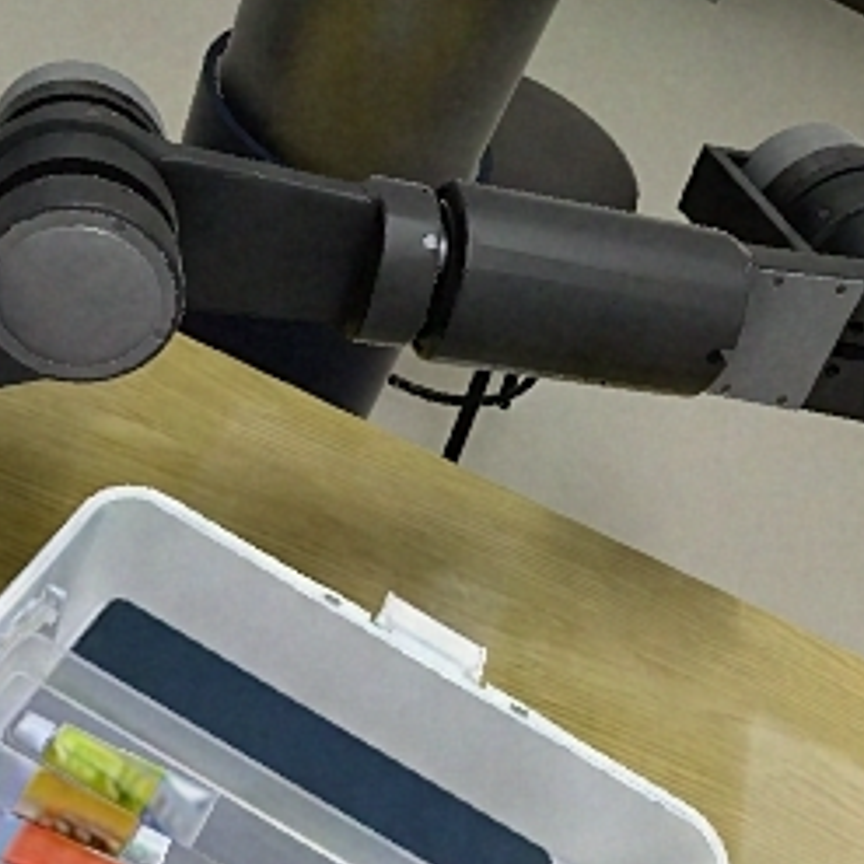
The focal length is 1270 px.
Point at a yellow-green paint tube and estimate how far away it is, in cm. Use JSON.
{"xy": [85, 753], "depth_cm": 37.8}
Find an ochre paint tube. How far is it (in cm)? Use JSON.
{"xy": [103, 823], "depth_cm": 36.6}
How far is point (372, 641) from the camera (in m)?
0.470
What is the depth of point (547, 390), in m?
1.938
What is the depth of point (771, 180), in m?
0.544
